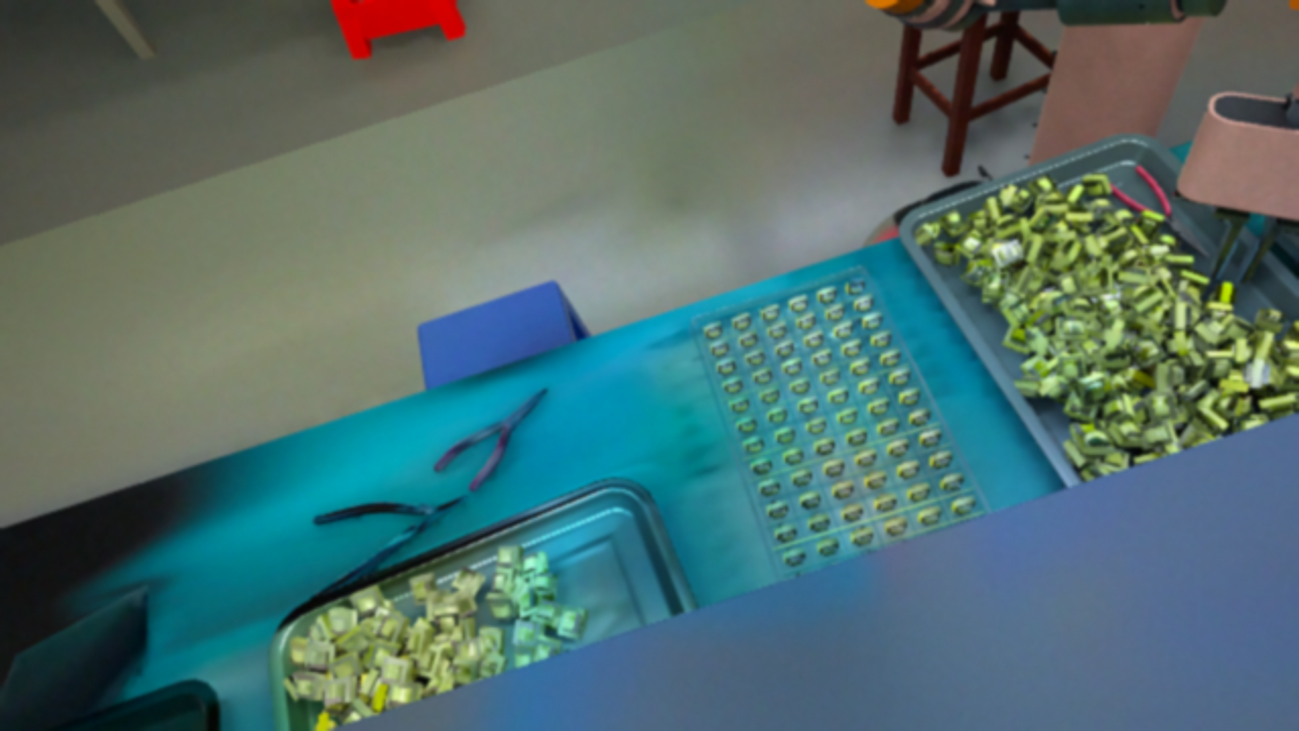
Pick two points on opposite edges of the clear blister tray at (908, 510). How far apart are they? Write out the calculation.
Physical size: about 19.9 cm
Edge pixels: (728, 453), (927, 386)
Apparent size = sqrt((927 - 728)^2 + (453 - 386)^2) = 210 px
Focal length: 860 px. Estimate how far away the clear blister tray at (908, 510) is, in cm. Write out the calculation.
Depth = focal length * physical size / apparent size = 860 * 19.9 / 210 = 81.5 cm
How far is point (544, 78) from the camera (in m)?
2.325
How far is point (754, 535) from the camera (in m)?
0.783
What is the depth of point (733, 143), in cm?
207.2
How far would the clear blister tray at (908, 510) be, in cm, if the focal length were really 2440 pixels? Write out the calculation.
Depth = focal length * physical size / apparent size = 2440 * 19.9 / 210 = 231.2 cm
